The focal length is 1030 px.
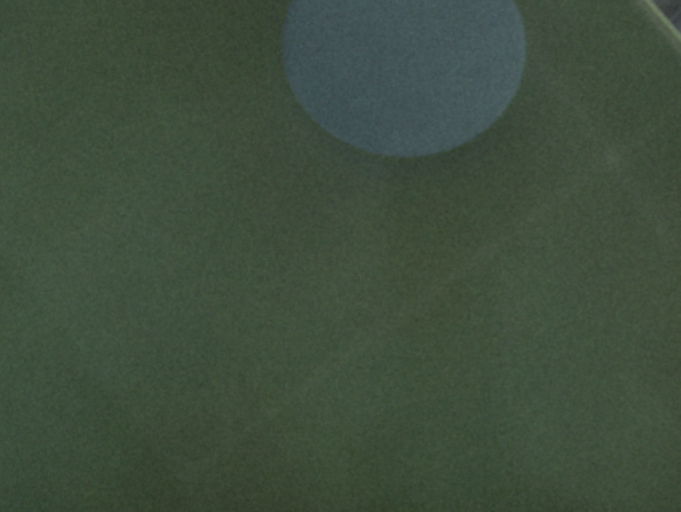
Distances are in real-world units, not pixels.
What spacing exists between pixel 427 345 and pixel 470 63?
4.0 cm

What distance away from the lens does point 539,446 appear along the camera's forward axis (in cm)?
14.2

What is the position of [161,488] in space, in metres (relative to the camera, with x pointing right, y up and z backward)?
(-0.025, -0.033, -0.148)

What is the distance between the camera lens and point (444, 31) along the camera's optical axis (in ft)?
0.472

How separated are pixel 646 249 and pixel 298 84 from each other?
53 mm

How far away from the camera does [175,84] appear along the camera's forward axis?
0.148 m

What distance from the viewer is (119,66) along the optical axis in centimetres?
14.9

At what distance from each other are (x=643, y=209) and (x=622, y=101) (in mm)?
15

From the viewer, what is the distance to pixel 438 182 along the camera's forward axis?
0.144m

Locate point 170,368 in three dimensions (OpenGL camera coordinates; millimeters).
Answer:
(-24, -16, -148)

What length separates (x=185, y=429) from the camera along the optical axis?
14.7cm

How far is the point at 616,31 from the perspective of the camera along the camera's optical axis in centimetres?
14.2

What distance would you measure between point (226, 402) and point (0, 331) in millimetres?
33

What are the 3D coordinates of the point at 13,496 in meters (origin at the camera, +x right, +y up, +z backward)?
(-0.046, -0.034, -0.150)

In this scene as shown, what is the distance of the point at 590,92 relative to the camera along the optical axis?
0.466 ft

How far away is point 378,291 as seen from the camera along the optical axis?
0.475 feet
